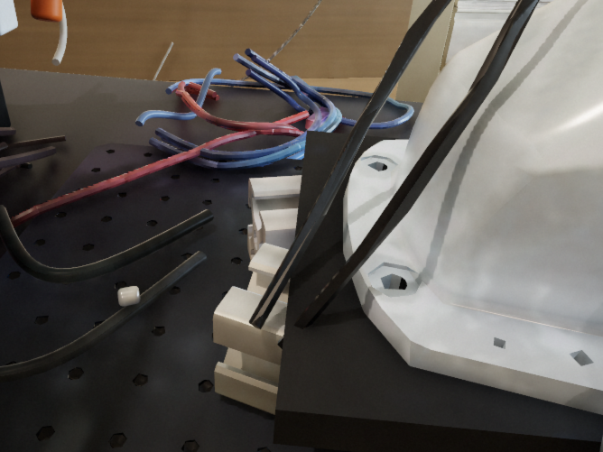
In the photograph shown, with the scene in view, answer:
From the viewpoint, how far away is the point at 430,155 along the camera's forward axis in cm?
14.9

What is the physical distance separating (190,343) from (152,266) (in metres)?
0.055

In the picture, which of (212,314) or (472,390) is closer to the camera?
(472,390)

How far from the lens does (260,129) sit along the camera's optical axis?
1.192 ft

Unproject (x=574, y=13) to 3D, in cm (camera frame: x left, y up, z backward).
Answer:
(-8.4, 6.5, -16.0)

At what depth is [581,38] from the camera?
149 millimetres

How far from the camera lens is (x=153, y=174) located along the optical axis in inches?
13.07

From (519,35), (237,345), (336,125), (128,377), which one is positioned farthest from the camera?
(336,125)

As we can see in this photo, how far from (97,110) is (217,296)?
0.857 feet

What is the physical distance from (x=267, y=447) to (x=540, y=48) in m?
0.159

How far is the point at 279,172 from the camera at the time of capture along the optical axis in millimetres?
345

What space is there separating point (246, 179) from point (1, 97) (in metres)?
0.198

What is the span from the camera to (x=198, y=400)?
202 mm

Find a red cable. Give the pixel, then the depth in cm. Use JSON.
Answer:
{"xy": [115, 180], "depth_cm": 30.7}

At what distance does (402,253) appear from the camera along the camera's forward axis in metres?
0.183

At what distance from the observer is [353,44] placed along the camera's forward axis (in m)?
1.019

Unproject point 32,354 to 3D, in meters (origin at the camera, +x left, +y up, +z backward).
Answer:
(0.108, -0.051, -0.213)

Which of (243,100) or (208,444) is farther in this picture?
(243,100)
